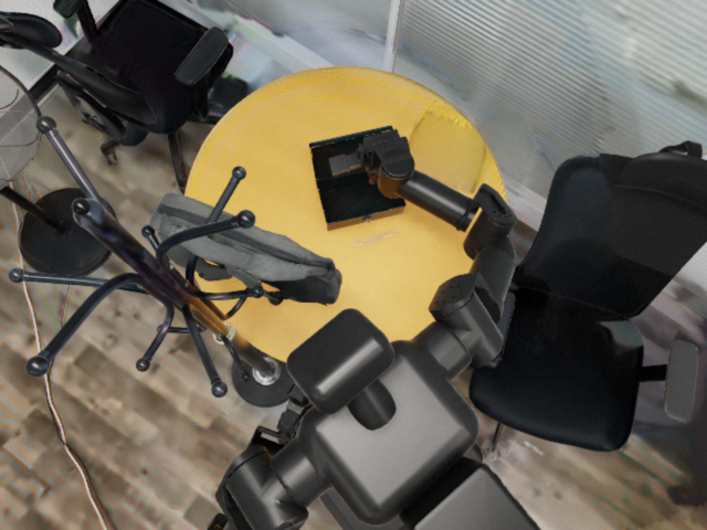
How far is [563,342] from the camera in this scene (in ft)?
5.861

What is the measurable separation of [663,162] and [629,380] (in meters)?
0.786

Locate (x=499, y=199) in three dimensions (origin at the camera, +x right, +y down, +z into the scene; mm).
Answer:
(326, -146, 1190)

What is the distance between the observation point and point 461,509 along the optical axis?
75.1 centimetres

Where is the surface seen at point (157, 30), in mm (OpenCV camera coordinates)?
(-780, -934, 2124)

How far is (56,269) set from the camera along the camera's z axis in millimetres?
2280

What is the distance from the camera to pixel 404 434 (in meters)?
0.852

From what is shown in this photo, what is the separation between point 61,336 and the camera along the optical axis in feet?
1.923

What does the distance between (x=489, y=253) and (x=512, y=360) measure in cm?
79.3

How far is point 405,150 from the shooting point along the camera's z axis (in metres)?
1.207

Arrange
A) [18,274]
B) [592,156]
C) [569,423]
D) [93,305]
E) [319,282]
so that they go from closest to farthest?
[93,305]
[18,274]
[319,282]
[592,156]
[569,423]

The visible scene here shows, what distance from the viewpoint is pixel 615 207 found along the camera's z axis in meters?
1.602

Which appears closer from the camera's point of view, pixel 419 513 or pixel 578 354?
pixel 419 513

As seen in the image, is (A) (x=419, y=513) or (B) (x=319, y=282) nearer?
(A) (x=419, y=513)

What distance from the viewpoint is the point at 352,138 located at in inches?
59.21

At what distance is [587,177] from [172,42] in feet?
5.333

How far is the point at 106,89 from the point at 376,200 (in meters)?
0.946
